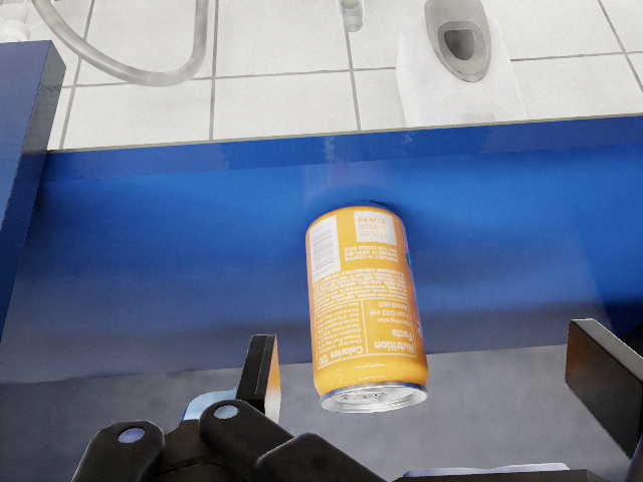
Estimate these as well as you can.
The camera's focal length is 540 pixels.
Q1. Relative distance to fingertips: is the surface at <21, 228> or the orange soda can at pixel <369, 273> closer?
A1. The orange soda can at pixel <369, 273>

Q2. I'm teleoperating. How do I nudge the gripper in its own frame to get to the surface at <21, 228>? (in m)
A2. Left by 0.164 m, up by 0.016 m and forward by 0.081 m

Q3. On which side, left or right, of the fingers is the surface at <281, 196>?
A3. Left

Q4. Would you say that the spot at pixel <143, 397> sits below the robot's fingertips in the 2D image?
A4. Yes

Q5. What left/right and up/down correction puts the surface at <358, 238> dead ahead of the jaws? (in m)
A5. Left by 0.009 m and up by 0.002 m

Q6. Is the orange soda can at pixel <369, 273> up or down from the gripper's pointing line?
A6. Down

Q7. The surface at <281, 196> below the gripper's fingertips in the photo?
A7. No

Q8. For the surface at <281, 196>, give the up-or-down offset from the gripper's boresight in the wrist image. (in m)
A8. Up by 0.022 m

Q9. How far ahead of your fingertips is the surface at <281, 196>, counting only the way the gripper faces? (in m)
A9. 0.129 m

